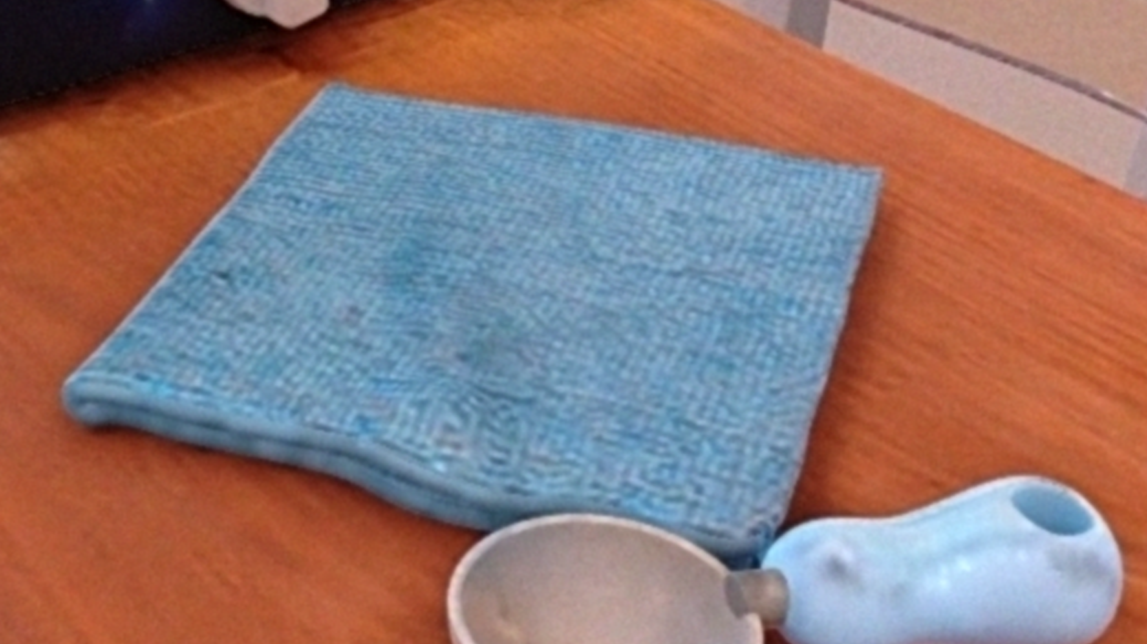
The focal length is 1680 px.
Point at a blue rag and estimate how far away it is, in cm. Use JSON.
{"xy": [499, 353], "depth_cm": 24.3}
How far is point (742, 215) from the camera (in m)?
0.275
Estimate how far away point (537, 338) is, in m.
0.247
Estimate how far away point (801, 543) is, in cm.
19.6
